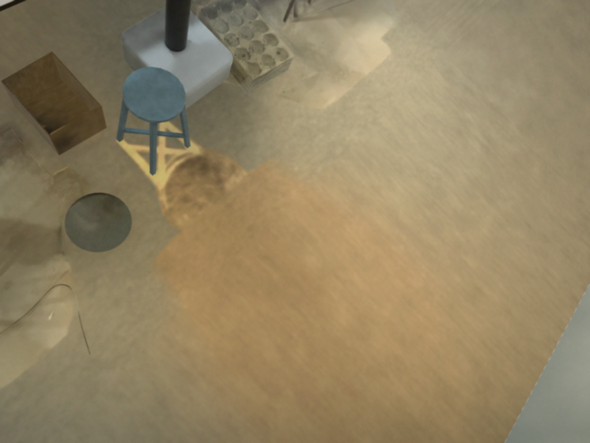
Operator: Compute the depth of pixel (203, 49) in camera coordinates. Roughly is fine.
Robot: 266 centimetres
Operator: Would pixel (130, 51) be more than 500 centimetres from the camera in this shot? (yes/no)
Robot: no
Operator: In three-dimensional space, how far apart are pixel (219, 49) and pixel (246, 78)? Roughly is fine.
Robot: 25 centimetres
